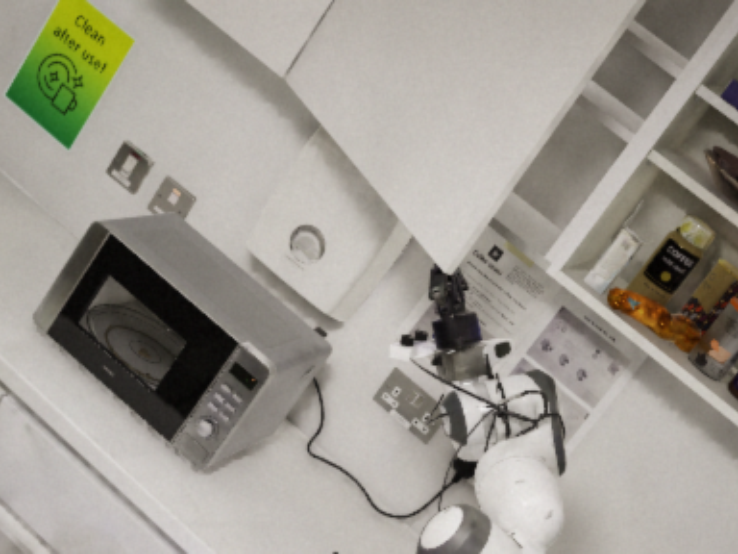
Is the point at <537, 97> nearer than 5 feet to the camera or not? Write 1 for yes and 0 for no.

0

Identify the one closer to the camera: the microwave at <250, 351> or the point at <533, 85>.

The point at <533, 85>.

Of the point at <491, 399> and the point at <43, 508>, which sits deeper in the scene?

The point at <43, 508>.

